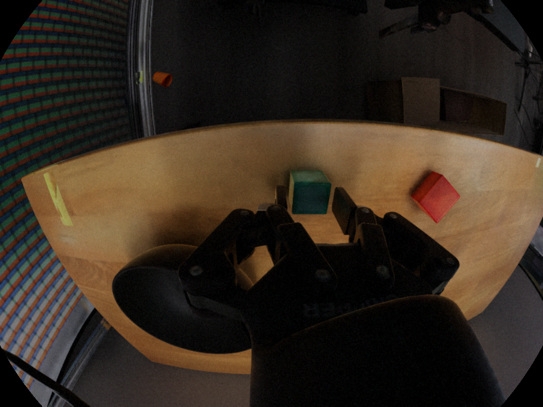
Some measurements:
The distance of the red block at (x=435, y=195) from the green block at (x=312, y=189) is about 12.9 centimetres.
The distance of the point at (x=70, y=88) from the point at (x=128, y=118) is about 33.4 centimetres.
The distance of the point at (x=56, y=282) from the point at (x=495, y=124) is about 187.1 centimetres.
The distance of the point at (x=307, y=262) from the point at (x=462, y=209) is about 27.5 centimetres.
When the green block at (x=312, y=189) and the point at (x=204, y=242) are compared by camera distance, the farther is the green block at (x=312, y=189).
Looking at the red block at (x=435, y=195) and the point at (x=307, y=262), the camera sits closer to the point at (x=307, y=262).
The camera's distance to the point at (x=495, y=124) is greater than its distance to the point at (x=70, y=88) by 21.2 centimetres.
